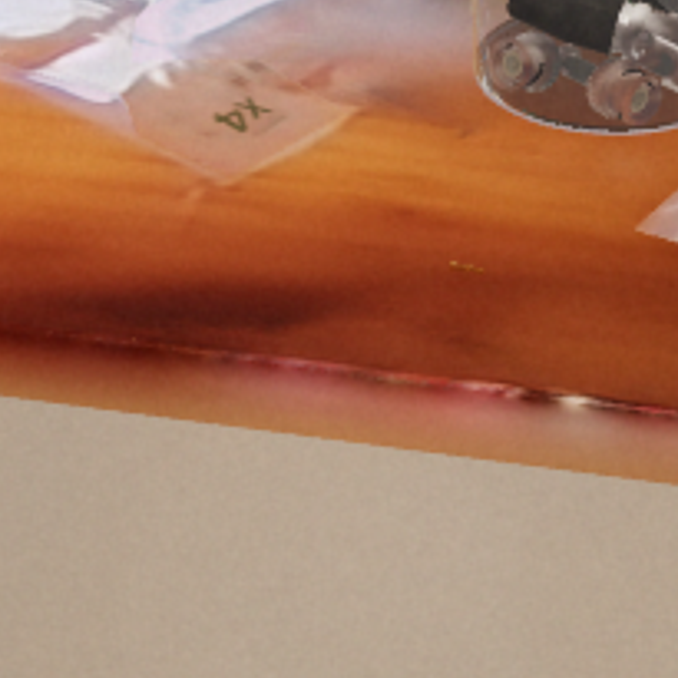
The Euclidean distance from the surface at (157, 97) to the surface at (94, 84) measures 2 centimeters.
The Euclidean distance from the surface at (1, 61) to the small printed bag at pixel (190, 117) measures 6 centimeters.
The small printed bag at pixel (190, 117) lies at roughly 129 centimeters from the camera.
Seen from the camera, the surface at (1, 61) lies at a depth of 132 centimeters.
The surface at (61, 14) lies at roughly 132 centimeters from the camera.
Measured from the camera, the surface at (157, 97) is 130 centimeters away.
